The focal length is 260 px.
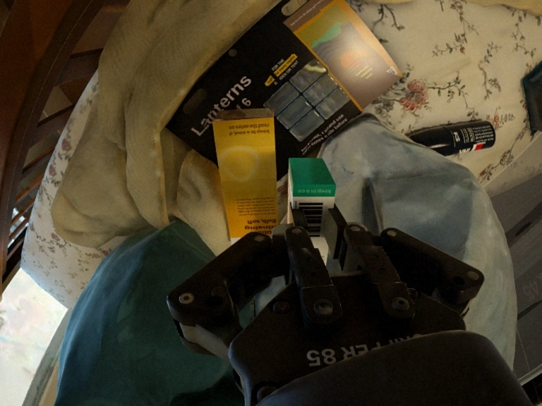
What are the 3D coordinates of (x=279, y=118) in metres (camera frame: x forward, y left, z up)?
(0.228, -0.008, 0.077)

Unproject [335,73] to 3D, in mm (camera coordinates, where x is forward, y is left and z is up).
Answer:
(207, -57, 115)

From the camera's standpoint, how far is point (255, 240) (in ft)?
0.388

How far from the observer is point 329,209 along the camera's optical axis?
15.4 cm

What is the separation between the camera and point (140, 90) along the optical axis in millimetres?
176

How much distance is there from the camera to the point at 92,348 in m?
0.168

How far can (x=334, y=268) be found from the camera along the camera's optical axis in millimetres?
255

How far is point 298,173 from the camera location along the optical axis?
162 mm

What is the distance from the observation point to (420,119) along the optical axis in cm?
24.6

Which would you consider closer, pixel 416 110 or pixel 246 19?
pixel 246 19

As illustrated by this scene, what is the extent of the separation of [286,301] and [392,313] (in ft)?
0.120

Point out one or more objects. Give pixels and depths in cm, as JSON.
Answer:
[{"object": "yellow orange box", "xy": [248, 146], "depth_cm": 20.5}]

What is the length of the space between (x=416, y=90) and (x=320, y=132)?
0.388 feet

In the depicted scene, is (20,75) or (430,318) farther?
(20,75)

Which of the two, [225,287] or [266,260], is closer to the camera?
[225,287]

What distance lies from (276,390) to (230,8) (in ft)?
0.675

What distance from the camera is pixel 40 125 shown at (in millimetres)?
212

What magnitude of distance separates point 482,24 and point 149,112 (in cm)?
35.1
